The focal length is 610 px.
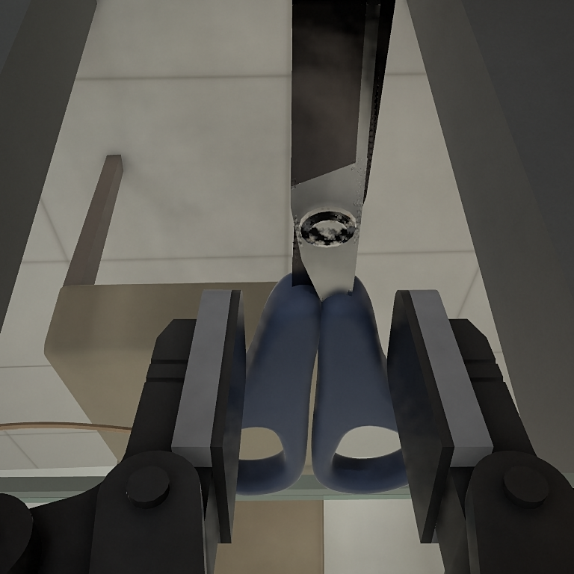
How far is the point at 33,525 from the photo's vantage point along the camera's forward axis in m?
0.069

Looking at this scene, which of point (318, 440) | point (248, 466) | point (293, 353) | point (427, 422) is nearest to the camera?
point (427, 422)

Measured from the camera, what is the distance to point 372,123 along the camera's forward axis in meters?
0.077

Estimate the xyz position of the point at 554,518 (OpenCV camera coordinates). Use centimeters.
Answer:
(3.0, 2.6, 7.0)

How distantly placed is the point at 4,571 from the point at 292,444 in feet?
0.298

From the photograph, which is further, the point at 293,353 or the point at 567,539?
the point at 293,353

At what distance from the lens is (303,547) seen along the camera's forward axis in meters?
1.108

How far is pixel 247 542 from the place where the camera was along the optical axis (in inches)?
44.04

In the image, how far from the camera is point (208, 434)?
81 mm

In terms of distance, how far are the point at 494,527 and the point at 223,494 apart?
0.118 ft

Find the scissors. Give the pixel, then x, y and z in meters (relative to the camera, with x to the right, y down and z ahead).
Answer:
[334, 196], at (0.007, -0.012, 0.084)

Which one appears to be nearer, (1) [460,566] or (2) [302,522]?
(1) [460,566]

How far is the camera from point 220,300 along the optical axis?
0.342 feet

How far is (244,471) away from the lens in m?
0.180

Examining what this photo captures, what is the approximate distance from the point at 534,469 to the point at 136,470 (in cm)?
4.9

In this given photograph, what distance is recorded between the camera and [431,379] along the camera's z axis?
8.9 cm

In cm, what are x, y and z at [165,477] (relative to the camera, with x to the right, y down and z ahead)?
(-1.4, 2.2, 7.2)

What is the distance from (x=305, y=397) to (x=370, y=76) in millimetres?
77
